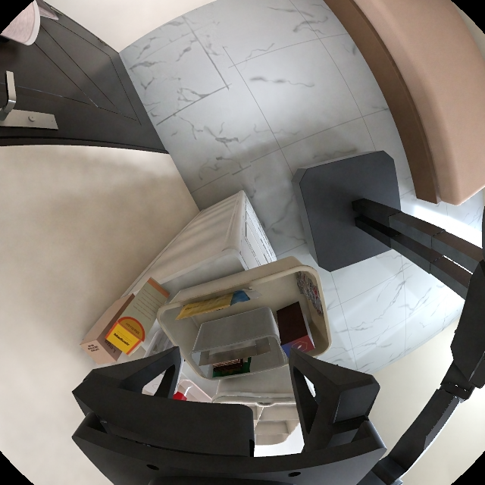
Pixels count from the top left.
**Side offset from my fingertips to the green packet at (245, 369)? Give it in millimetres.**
11 mm to the right

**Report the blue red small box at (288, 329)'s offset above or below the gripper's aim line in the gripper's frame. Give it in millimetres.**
78 mm down

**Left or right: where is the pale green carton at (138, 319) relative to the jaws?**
left

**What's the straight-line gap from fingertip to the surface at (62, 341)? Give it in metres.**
0.322 m

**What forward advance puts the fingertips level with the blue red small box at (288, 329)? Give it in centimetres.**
17.1 cm

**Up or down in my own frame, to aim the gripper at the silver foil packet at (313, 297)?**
down

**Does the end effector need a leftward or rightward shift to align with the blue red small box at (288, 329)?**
right

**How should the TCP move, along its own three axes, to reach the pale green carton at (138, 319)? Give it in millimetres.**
141 mm to the left, 46 mm down, 129 mm forward

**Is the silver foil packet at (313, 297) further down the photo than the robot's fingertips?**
no

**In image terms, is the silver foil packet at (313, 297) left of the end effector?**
no

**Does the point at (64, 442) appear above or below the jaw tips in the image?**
below

